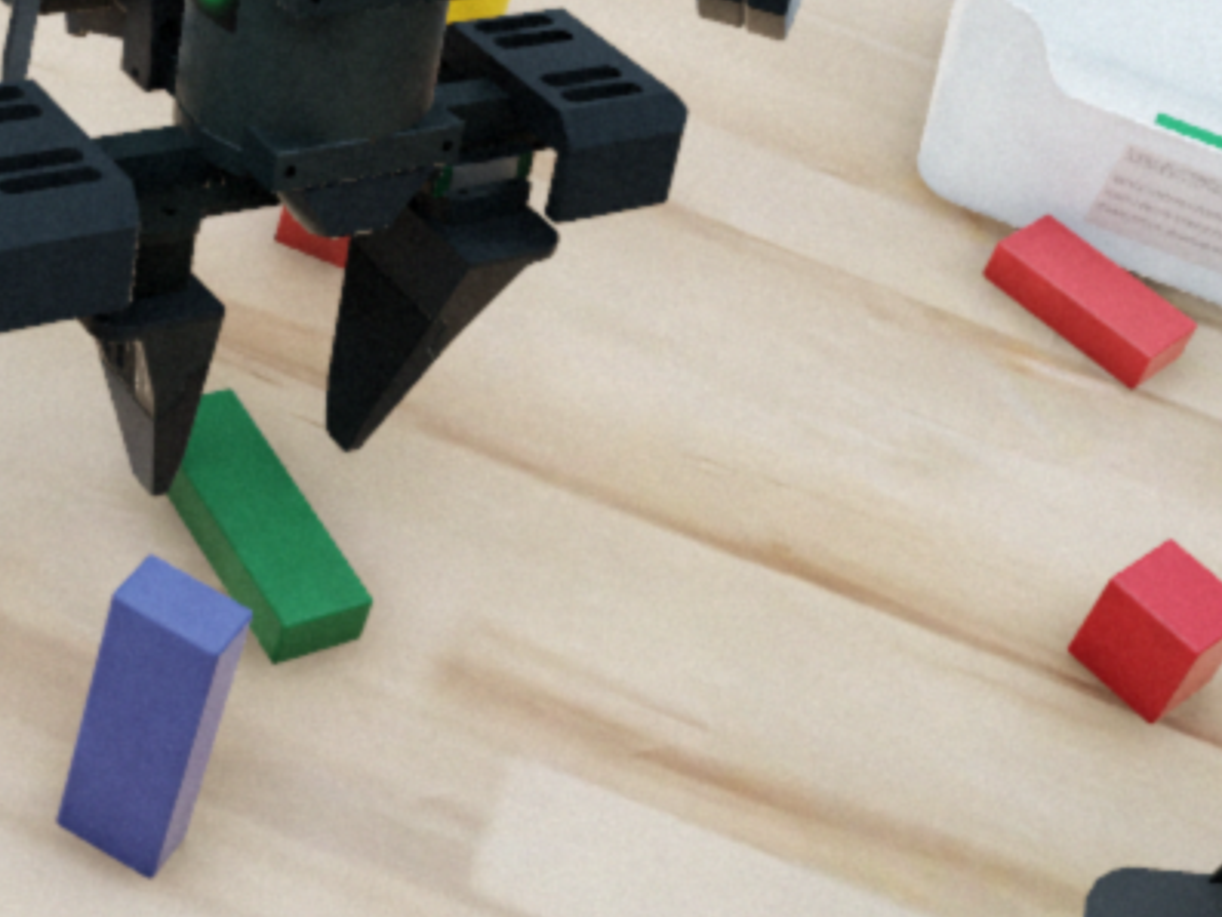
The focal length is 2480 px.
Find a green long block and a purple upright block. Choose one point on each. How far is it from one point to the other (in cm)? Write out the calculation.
Green long block: at (309, 601), depth ≈ 58.7 cm
Purple upright block: at (173, 724), depth ≈ 50.4 cm
Difference across the image ≈ 2.4 cm
Depth difference = 58.7 - 50.4 = 8.3 cm
Straight-line distance = √(difference across the image² + depth difference²) = √(2.4² + 8.3²) = 8.6 cm
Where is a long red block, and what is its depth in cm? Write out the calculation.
Position in the image: (1097, 330)
Edge pixels: (1004, 237), (1171, 362)
Apparent size = √((1171 - 1004)² + (362 - 237)²) = 209 px
True size ≈ 6.4 cm
Depth = focal length × true size / apparent size = 2480 × 6.4 / 209 = 75.9 cm
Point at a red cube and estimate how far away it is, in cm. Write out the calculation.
Position in the image: (1189, 629)
Edge pixels: (1108, 689), (1210, 572)
Apparent size = √((1210 - 1108)² + (689 - 572)²) = 155 px
True size ≈ 4.1 cm
Depth = focal length × true size / apparent size = 2480 × 4.1 / 155 = 65.6 cm
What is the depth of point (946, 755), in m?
0.63
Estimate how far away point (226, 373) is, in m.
0.66
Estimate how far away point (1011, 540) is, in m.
0.70
